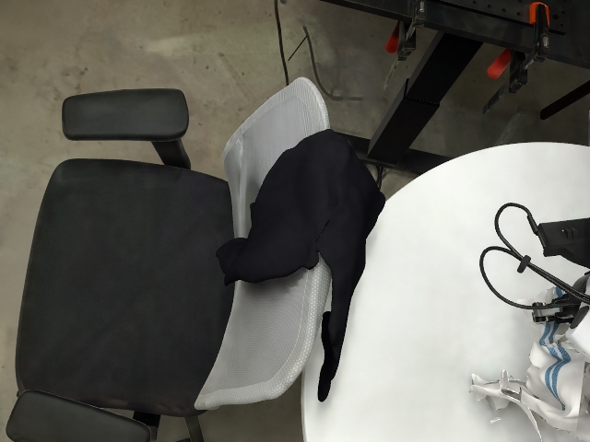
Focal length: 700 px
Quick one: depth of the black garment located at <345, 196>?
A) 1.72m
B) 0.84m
B
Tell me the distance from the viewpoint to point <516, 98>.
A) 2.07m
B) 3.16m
A
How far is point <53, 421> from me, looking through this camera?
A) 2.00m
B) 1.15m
B
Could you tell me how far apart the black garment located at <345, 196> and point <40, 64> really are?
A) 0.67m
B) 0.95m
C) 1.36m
C
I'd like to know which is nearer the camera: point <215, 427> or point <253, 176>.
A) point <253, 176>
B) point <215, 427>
A
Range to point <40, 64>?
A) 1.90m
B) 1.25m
A
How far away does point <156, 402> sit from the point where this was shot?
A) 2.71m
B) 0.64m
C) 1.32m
C
